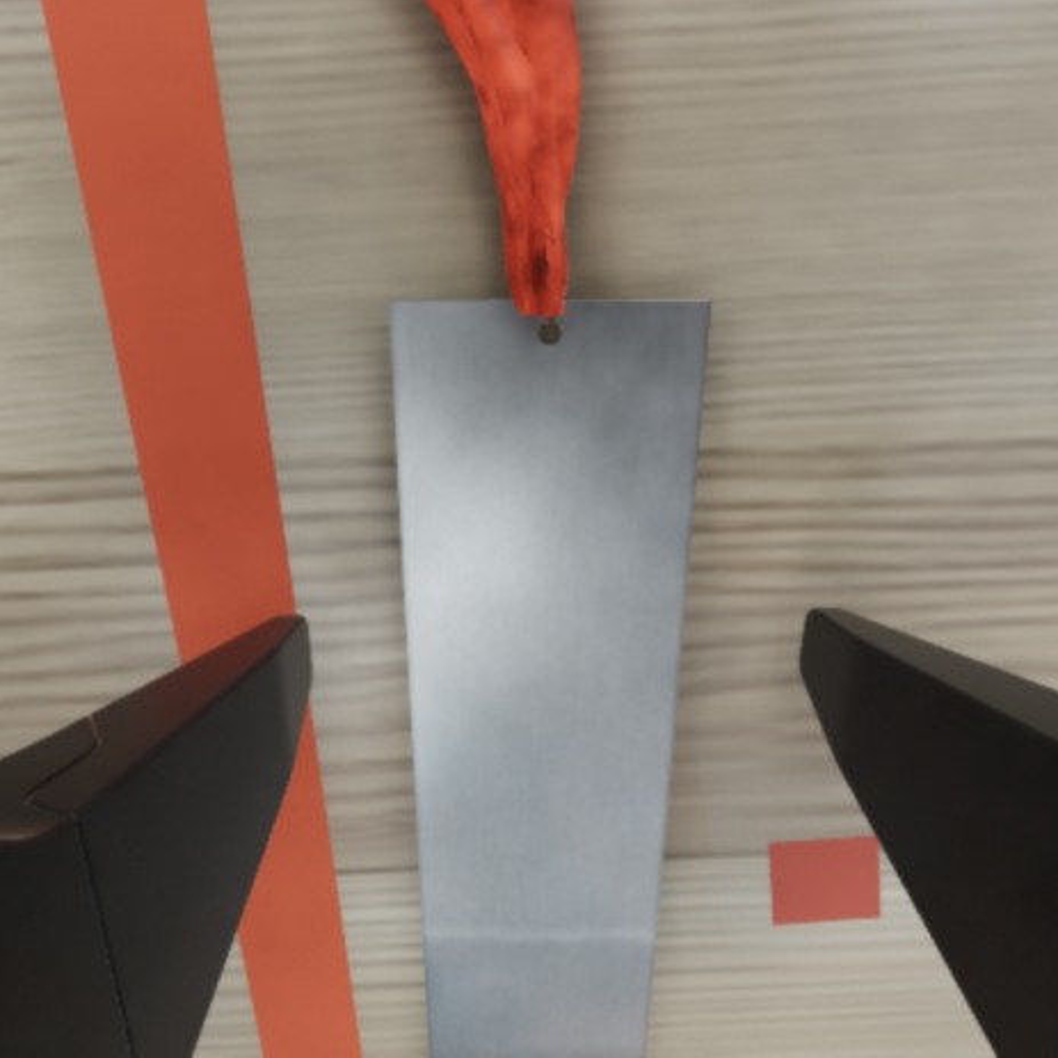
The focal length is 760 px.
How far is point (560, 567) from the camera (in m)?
0.116
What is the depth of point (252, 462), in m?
0.114
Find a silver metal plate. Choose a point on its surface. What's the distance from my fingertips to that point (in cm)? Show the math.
Where the fingertips would meet: at (558, 647), depth ≈ 10.9 cm
Silver metal plate: at (535, 739), depth ≈ 12.7 cm
Forward = object depth - fingertip depth = 12.7 - 10.9 = 1.8 cm
Right of the fingertips ≈ -0.3 cm
Down from the fingertips ≈ 1.9 cm
Total distance = √(forward² + right² + down²) = √(1.8² + (-0.3)² + 1.9²) = 2.6 cm
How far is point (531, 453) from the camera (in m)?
0.110
